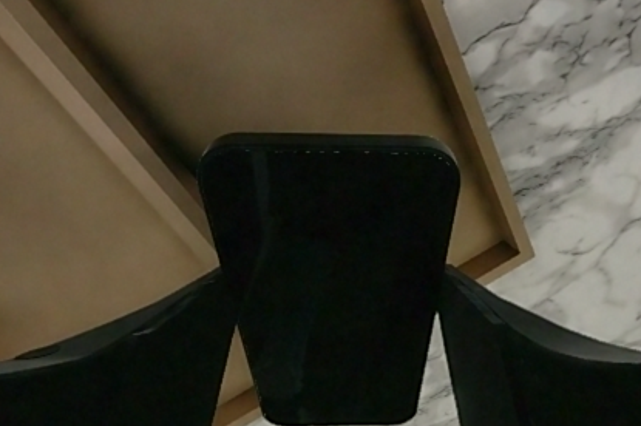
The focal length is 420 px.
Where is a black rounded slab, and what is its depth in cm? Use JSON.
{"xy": [345, 340], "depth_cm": 15.7}
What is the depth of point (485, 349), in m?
0.10
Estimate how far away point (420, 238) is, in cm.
12.6
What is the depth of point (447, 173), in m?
0.11
